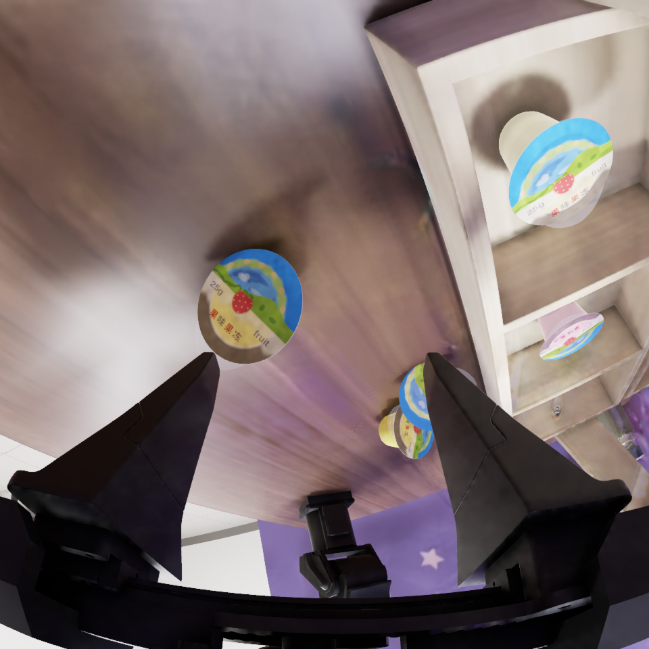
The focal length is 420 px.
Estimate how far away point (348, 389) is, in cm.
30.0
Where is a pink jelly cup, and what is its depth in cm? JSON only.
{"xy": [570, 324], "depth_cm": 22.7}
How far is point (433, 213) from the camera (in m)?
0.187
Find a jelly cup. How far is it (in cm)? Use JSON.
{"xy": [574, 155], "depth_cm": 12.7}
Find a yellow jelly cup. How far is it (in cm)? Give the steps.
Pixel: (241, 293)
Opposite edges: (249, 249), (249, 363)
Size in the image = 363 − 249 = 114 px
Physical size ≈ 4.9 cm
Distance = focal length × physical size ÷ size in the image = 420 × 4.9 ÷ 114 = 18.1 cm
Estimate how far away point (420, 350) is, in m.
0.280
